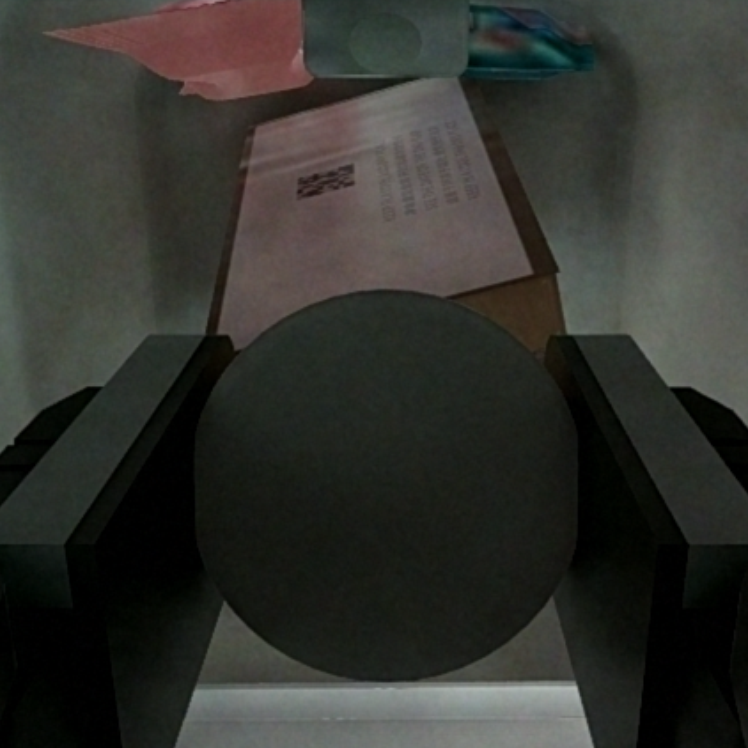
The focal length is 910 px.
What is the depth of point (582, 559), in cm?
6.7
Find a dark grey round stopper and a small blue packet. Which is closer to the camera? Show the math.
Dark grey round stopper: at (401, 507), depth: about 6.8 cm
Small blue packet: at (569, 45), depth: about 22.4 cm
Depths: 6.8 < 22.4
Closer to the camera: dark grey round stopper
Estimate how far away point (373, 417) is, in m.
0.07
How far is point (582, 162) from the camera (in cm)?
24.6
